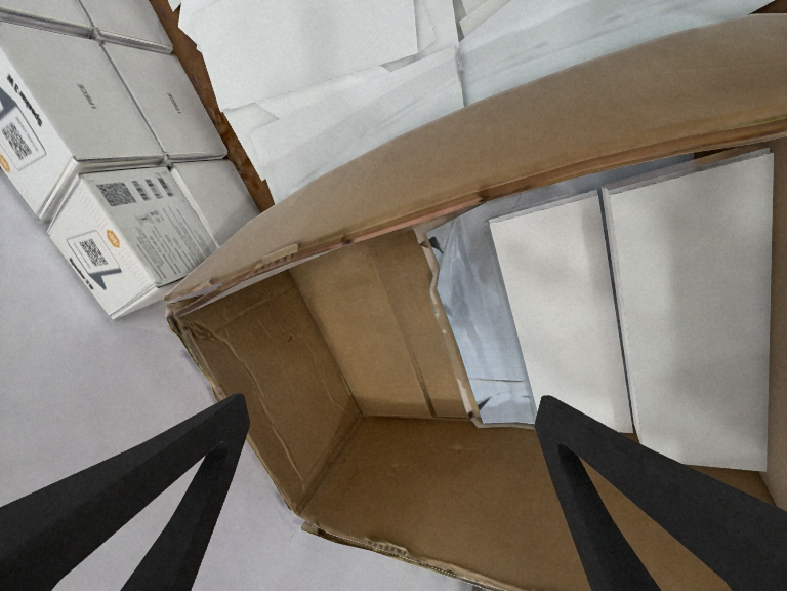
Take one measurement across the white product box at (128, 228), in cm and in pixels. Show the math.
Actual span ~ 17.7 cm
Opposite edges: (74, 269), (181, 189)
Apparent span = sqrt((181 - 74)**2 + (269 - 189)**2) = 134 px
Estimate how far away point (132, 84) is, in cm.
36.1
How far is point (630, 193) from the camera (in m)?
0.220
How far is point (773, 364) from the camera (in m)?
0.224
